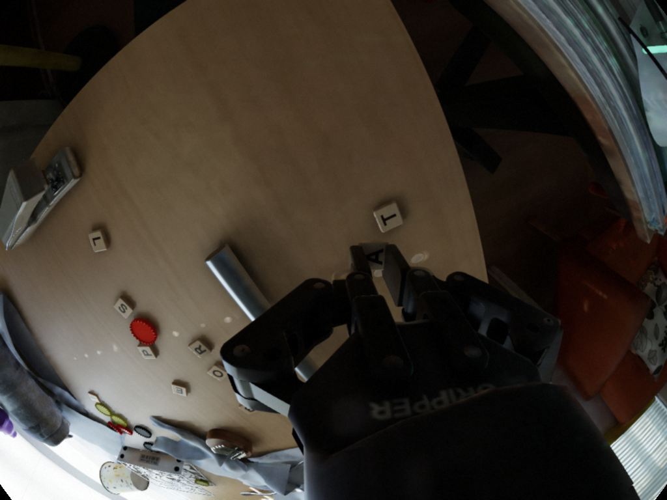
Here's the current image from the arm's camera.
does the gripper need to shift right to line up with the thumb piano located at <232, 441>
No
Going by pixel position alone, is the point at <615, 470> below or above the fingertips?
Below
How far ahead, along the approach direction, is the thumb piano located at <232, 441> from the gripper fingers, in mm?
22 mm
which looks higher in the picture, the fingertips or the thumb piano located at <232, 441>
The fingertips
